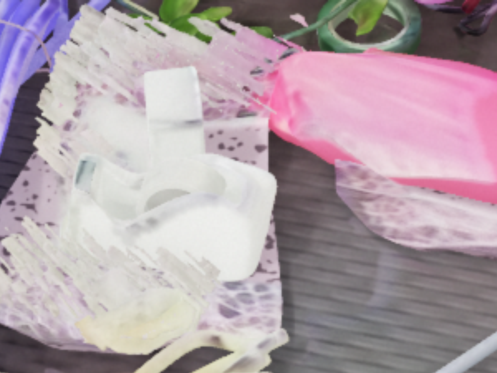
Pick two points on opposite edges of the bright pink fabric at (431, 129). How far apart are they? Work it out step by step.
Physical span ≈ 7.3 cm
Edges: (420, 187), (445, 59)
Span in the image = √((445 − 420)² + (187 − 59)²) = 130 px
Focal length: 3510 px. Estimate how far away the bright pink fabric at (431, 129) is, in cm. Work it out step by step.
Depth = focal length × physical span ÷ span in the image = 3510 × 7.3 ÷ 130 = 197.1 cm
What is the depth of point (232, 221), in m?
1.836
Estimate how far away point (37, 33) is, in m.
1.958
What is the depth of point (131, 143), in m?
1.919
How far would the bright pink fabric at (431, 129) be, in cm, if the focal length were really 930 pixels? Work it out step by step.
Depth = focal length × physical span ÷ span in the image = 930 × 7.3 ÷ 130 = 52.2 cm
